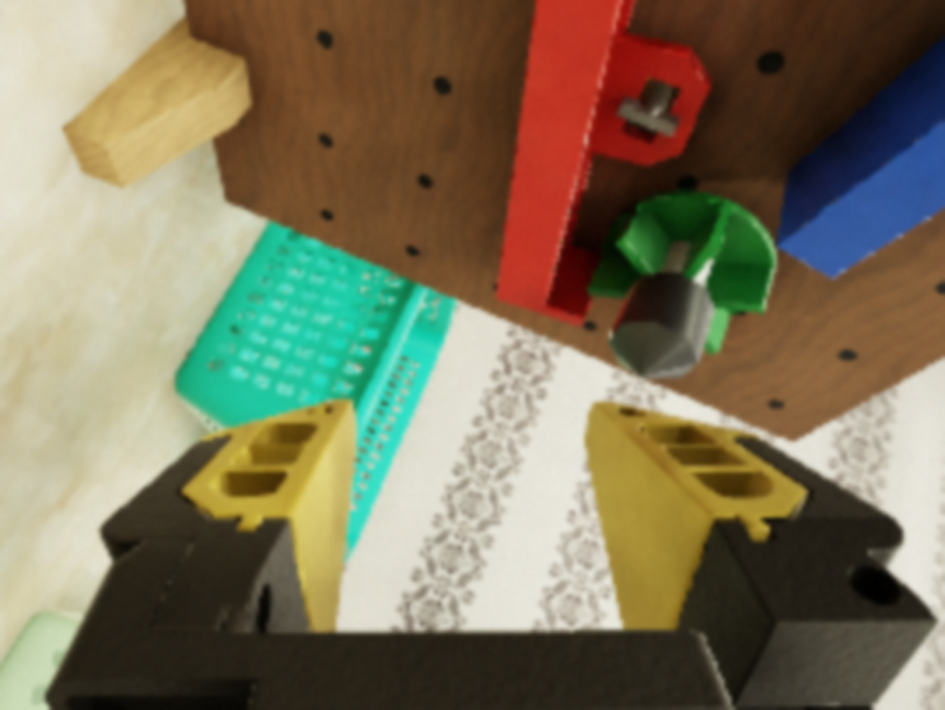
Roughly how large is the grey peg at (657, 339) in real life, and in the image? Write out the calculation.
True size: about 3.2 cm
Edge pixels: (641, 377), (685, 276)
Size in pixels = sqrt((685 - 641)^2 + (377 - 276)^2) = 110 px
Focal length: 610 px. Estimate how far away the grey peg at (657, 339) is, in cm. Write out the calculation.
Depth = focal length * true size / size in pixels = 610 * 3.2 / 110 = 17.7 cm
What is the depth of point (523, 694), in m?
0.061
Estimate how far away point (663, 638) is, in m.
0.066
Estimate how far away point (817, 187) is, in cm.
14.9
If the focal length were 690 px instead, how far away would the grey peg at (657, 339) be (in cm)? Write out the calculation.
Depth = focal length * true size / size in pixels = 690 * 3.2 / 110 = 20.1 cm
